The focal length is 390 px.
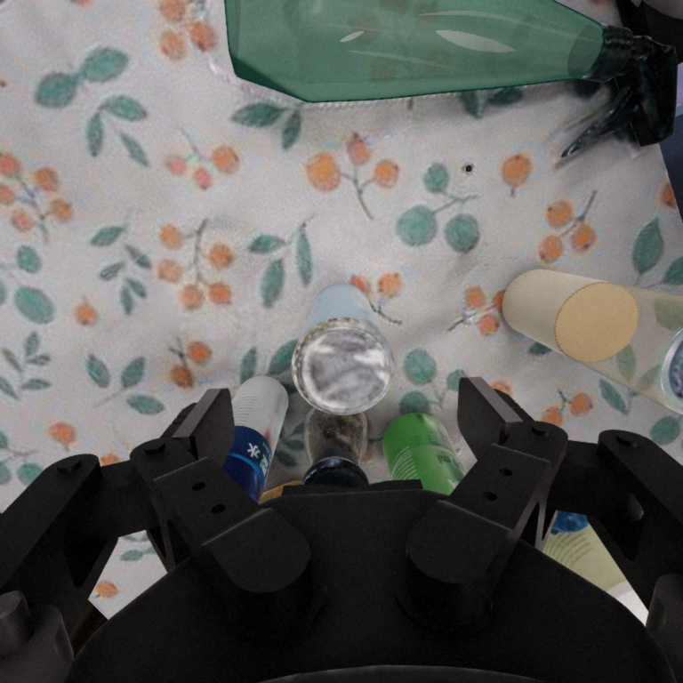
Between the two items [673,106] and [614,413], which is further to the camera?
[614,413]

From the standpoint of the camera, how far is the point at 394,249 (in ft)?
1.091

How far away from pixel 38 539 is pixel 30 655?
1.9cm

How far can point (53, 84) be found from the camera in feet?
0.971

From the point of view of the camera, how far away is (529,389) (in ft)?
1.215

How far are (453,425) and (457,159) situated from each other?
0.237 meters

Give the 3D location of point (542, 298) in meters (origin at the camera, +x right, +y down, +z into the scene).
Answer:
(0.145, -0.031, 0.283)

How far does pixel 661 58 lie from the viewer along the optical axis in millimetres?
271

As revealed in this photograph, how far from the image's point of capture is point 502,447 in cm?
8.7

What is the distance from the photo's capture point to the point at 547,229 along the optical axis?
32.9cm

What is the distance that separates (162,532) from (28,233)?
1.155 feet

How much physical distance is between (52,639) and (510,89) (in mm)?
380

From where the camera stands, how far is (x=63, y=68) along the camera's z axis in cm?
29.3

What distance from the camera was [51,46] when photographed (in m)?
0.289

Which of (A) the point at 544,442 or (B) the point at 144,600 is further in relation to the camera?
(A) the point at 544,442

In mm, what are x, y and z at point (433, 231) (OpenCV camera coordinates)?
(77, -92, 329)

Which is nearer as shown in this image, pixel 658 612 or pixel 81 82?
pixel 658 612

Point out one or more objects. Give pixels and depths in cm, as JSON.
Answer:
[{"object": "clear beige container", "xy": [562, 309], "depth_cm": 25.7}, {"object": "blue-capped white bottle", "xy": [253, 419], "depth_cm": 28.4}]
